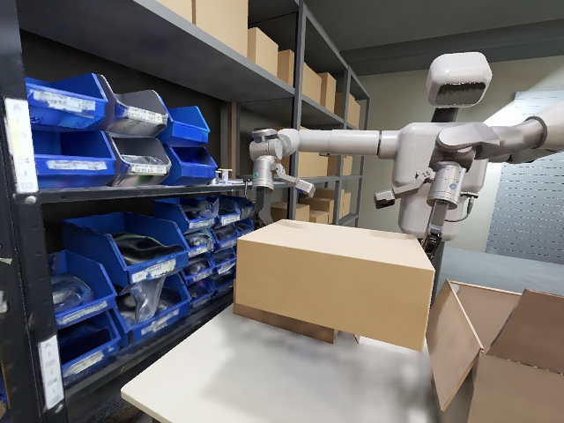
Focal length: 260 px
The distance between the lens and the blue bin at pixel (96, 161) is twenty-two inches.
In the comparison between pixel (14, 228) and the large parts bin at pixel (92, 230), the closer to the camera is pixel (14, 228).
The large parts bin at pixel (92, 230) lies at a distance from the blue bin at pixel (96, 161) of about ten inches.
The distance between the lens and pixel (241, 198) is forty-eight inches.
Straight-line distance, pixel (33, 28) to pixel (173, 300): thirty-six inches.
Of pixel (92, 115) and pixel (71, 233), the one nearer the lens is pixel (92, 115).
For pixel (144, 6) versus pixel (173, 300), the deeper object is pixel (173, 300).
